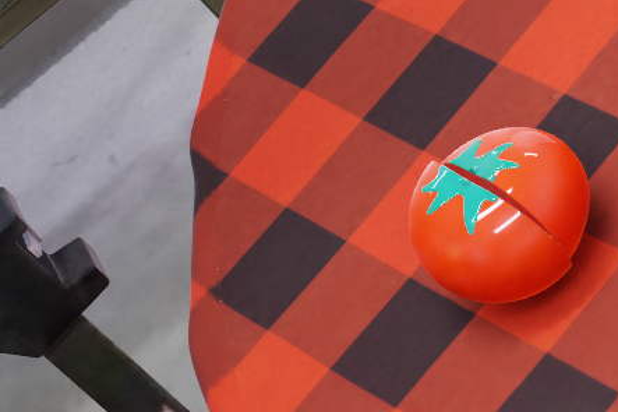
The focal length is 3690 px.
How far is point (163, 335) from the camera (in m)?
2.563
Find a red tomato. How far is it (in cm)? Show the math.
Position in the image: (484, 231)
Endpoints: (410, 205), (546, 287)
Size in pixels = √((546 − 410)² + (287 − 205)²) = 159 px
Actual size ≈ 5.1 cm
Depth = focal length × actual size ÷ size in pixels = 3690 × 5.1 ÷ 159 = 118.4 cm
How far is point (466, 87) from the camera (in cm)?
126.8
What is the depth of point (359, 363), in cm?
120.3
